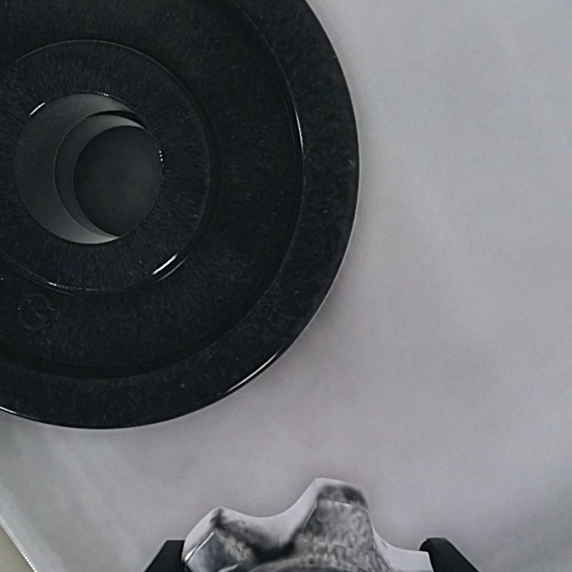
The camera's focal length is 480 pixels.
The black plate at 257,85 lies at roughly 3.2 inches from the camera.
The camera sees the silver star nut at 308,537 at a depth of 3.3 inches.
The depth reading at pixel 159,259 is 3.2 inches.
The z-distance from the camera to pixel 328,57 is 3.0 inches.
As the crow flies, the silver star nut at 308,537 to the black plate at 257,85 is 3.1 inches.
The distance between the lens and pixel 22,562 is 5.1 inches.
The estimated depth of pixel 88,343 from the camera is 3.5 inches.
